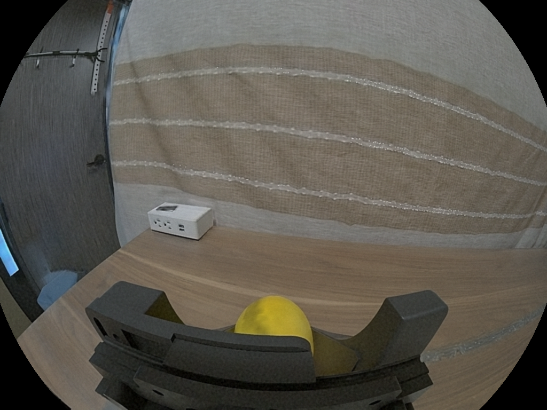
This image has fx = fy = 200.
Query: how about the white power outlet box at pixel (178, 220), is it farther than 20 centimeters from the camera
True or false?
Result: True
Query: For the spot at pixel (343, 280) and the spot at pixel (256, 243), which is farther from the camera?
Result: The farther one is the spot at pixel (256, 243).
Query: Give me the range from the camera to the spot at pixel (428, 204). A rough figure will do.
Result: Somewhere near 33 centimeters.
